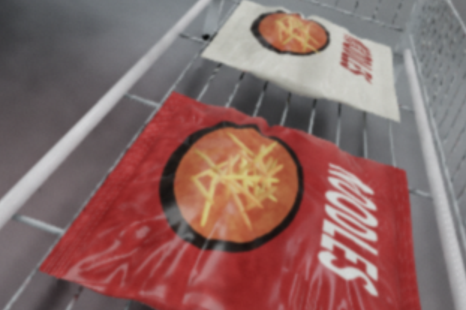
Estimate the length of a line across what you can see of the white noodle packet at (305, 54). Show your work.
Real size ≈ 18.0 cm
Endpoints: (222, 27), (394, 84)
Apparent size = √((394 - 222)² + (84 - 27)²) = 181 px
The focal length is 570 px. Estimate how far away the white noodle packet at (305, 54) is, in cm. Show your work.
Depth = focal length × real size / apparent size = 570 × 18.0 / 181 = 56.7 cm
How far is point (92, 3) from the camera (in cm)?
78.4
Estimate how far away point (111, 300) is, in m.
0.361
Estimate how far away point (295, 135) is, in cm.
38.7
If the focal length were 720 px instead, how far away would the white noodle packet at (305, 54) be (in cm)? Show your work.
Depth = focal length × real size / apparent size = 720 × 18.0 / 181 = 71.6 cm
